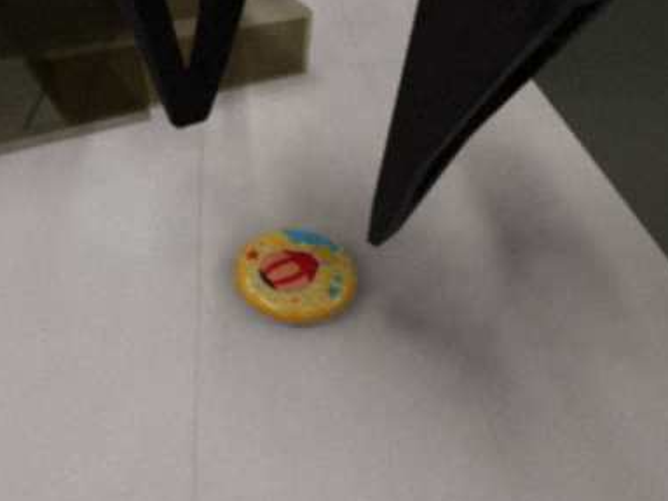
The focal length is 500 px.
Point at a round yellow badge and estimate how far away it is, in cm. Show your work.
Pixel: (283, 269)
Edges: (234, 275), (355, 275)
Size in the image = 355 - 234 = 121 px
True size ~ 4.3 cm
Distance = focal length * true size / size in the image = 500 * 4.3 / 121 = 17.8 cm
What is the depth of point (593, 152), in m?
1.388
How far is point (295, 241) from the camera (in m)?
0.186
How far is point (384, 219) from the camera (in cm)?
12.8
